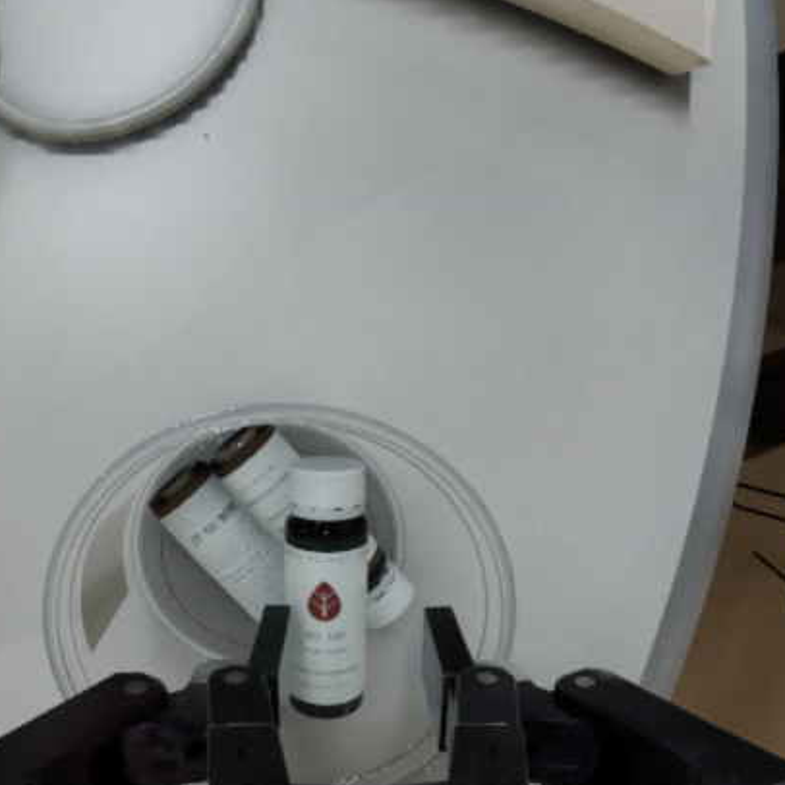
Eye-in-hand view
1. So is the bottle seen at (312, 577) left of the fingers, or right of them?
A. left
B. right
A
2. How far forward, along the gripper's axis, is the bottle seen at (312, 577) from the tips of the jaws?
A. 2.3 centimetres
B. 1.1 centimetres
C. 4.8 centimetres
B
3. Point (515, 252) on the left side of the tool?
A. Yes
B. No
B
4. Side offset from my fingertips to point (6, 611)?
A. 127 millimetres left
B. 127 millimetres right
A
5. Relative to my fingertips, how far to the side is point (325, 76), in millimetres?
10 millimetres left.
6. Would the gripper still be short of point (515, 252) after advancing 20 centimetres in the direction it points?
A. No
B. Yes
A
